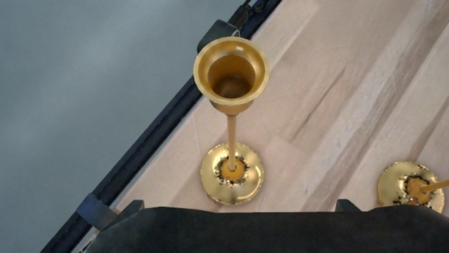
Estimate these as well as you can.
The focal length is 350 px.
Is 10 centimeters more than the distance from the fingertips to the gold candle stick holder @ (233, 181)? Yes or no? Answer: no
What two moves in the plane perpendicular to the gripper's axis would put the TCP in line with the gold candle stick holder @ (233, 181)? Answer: 0.3 centimeters right; 12.2 centimeters down
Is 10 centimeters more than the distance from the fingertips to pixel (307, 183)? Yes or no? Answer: no
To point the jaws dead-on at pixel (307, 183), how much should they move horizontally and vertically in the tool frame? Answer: 8.2 centimeters right; 13.2 centimeters down
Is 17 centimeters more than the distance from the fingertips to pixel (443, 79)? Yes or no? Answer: no
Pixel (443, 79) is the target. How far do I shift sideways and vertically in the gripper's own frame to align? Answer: 24.7 centimeters right; 4.7 centimeters down
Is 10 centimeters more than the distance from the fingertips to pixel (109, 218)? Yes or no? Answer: no
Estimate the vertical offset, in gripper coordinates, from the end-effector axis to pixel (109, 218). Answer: 15.4 centimeters down
